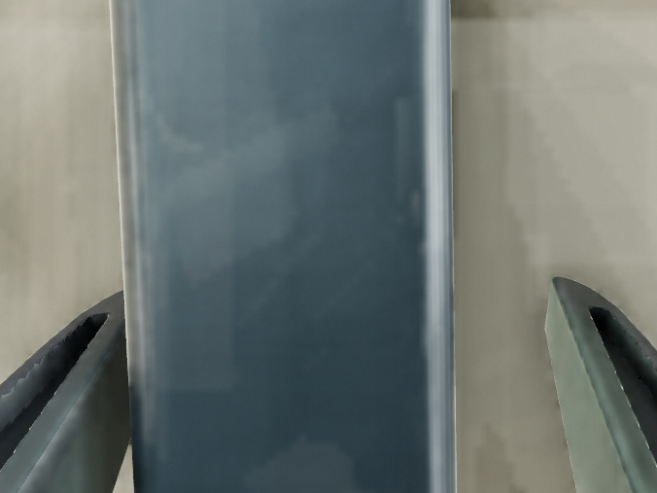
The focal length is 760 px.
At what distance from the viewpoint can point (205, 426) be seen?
78 mm

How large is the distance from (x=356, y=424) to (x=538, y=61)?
8.3 cm

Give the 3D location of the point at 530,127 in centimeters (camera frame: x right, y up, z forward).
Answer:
(3.7, 2.2, 13.4)

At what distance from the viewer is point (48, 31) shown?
0.137m

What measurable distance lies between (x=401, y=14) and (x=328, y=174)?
0.66 inches

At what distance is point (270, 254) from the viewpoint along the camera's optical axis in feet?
0.246

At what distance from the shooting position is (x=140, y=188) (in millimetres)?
75

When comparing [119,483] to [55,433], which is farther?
[119,483]

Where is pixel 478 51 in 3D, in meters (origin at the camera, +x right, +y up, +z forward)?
(0.027, 0.035, 0.133)

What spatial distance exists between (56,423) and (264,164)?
0.033m

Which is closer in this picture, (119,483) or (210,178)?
(210,178)

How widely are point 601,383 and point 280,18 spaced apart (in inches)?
1.95

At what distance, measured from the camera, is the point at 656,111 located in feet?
0.433

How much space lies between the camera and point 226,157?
7.4 cm

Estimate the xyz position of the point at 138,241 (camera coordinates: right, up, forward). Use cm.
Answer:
(-1.8, 0.1, 7.6)

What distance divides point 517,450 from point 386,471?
7.2 centimetres

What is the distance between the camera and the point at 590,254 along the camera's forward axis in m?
0.136

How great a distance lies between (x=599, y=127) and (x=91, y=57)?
9.2 cm

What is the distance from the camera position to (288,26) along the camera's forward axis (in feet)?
0.236

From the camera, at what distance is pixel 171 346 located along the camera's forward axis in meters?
0.077

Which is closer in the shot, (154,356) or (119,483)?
(154,356)
